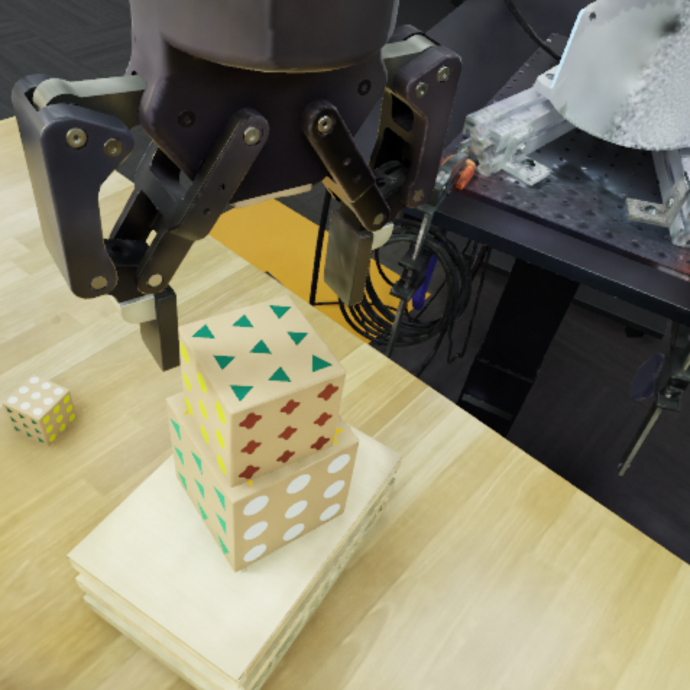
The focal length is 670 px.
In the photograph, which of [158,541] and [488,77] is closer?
[158,541]

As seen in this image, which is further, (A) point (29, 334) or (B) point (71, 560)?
(A) point (29, 334)

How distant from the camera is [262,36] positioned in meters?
0.167

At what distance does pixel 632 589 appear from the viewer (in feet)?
1.390

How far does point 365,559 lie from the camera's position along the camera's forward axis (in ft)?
1.369

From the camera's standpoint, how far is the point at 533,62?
0.892 m

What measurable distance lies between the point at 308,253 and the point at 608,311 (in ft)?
2.561

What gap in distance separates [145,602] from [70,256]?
19.8 centimetres

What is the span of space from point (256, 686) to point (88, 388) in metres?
0.249

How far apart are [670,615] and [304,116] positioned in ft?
1.257

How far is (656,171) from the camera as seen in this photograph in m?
0.732

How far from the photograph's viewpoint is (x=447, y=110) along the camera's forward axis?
0.247 meters

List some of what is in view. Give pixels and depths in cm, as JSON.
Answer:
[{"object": "light wood cube", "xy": [266, 525], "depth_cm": 32.3}, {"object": "wooden crate", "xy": [175, 583], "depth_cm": 33.2}]

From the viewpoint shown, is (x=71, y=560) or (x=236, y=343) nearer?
(x=236, y=343)

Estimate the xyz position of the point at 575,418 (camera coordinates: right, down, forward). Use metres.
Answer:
(0.516, 0.166, 1.494)

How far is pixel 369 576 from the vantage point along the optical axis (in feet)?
1.343

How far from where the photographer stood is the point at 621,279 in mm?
607

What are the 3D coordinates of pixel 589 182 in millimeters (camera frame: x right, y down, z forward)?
(252, -166, 703)
